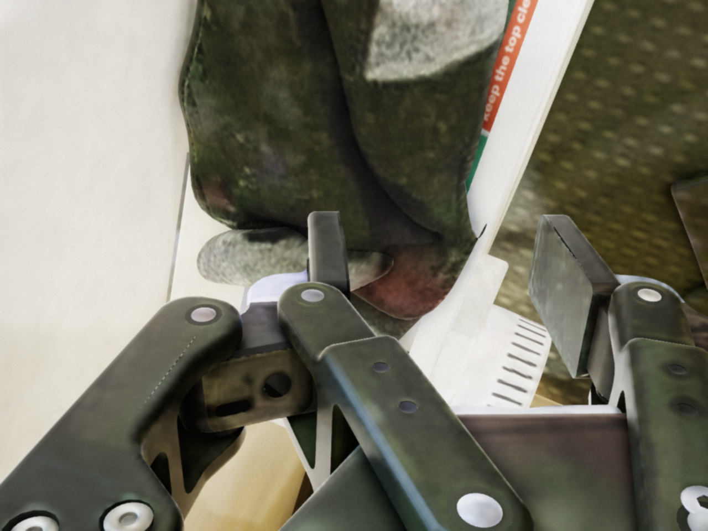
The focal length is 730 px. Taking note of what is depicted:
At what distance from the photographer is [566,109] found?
0.834m

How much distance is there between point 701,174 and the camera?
801mm

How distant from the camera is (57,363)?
0.263 metres

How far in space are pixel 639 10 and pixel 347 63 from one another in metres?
0.651

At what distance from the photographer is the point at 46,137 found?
0.207 meters

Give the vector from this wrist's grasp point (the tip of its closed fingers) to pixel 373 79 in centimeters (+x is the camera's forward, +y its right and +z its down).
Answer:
(4.7, -1.4, -5.2)

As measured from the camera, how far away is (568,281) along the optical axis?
151mm

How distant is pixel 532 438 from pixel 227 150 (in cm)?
17.6

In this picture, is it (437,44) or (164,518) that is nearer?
(164,518)

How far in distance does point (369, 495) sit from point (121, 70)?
0.182 metres

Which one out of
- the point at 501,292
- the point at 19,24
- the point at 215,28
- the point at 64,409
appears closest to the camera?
the point at 19,24

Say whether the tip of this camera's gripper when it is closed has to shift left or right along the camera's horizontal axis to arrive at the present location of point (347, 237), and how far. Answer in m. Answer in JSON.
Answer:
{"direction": "left", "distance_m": 0.022}

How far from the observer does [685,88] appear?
783 millimetres

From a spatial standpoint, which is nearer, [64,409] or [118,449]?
[118,449]

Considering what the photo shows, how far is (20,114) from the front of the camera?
0.634 ft

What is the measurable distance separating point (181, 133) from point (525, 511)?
0.771 ft

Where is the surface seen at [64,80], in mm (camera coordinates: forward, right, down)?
(205, -81, -52)

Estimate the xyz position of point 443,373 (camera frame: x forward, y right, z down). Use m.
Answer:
(0.303, 0.037, 0.045)

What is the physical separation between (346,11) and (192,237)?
131 millimetres

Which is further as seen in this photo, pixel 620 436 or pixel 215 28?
pixel 215 28

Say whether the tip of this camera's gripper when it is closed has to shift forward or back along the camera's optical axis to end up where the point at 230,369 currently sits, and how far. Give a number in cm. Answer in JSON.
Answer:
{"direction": "back", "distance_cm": 5.7}

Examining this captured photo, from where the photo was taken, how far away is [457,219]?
0.819 feet

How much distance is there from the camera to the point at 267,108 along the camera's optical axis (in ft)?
0.780

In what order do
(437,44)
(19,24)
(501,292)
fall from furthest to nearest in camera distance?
(501,292) → (437,44) → (19,24)

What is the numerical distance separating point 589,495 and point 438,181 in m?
0.159

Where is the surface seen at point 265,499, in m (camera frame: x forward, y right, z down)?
(0.815, -0.098, 0.261)

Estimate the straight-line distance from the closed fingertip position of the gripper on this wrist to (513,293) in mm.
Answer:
803
